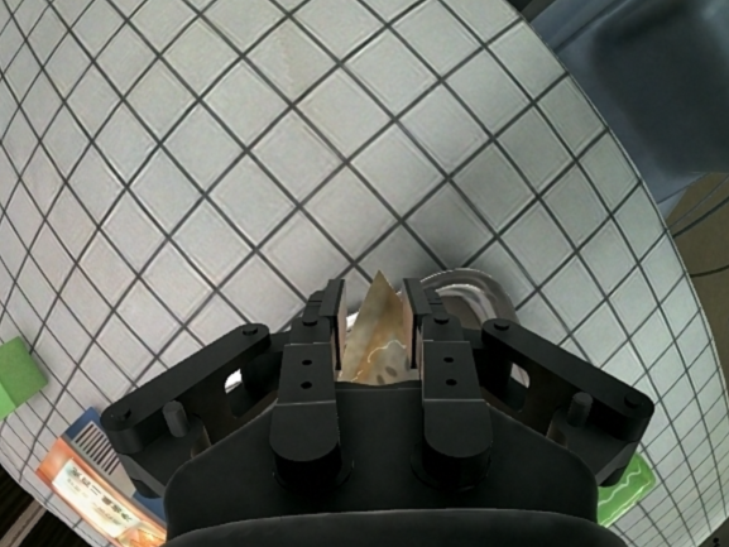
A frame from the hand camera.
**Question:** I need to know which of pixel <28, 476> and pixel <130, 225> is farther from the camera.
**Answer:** pixel <28, 476>

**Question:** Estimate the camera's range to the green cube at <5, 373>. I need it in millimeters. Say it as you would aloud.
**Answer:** two hundred six millimetres

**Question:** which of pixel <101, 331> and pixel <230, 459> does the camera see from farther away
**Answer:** pixel <101, 331>

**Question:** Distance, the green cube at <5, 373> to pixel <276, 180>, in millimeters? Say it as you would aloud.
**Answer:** two hundred eighty-seven millimetres

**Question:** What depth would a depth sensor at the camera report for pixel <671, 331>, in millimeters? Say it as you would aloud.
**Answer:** two hundred forty-three millimetres

